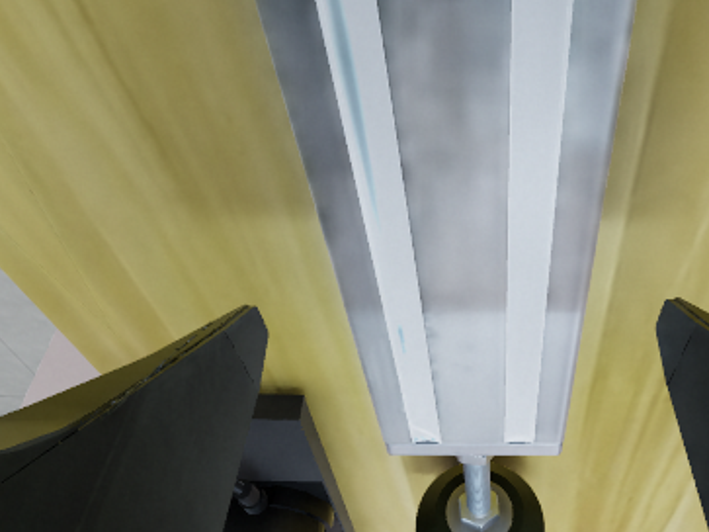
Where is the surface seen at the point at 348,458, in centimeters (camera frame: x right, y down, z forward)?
(-0.1, 9.2, 33.0)

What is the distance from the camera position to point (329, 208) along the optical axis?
0.140 metres

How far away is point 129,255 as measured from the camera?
218 mm

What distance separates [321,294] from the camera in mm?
223

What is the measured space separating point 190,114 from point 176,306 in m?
0.087

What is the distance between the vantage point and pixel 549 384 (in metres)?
0.186

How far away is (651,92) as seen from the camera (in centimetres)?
14.5

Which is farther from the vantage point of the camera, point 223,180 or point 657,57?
point 223,180

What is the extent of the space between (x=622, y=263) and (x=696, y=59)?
72 millimetres

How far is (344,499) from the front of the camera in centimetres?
37.6

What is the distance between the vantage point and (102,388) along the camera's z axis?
103mm

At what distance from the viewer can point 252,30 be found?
14.7 cm

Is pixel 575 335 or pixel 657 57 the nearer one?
pixel 657 57

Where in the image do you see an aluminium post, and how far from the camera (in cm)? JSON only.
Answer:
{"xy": [483, 96], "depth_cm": 11.3}

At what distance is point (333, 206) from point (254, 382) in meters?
0.041

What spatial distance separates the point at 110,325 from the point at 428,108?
0.173 metres

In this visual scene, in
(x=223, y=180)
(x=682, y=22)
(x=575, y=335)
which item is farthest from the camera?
(x=223, y=180)

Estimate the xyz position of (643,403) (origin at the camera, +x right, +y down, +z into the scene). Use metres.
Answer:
(0.117, 0.055, 0.261)
